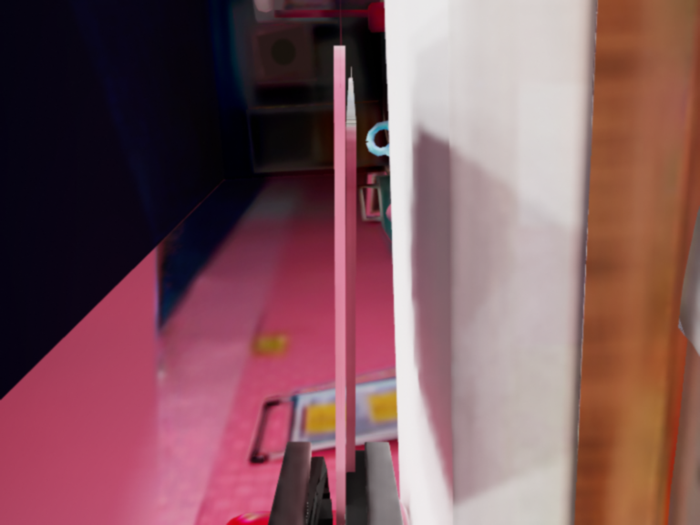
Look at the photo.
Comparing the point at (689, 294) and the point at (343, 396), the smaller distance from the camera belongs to the point at (343, 396).
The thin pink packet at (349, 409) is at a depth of 10.0 cm.
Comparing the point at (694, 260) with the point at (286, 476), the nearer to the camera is the point at (286, 476).
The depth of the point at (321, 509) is 9.6 cm.
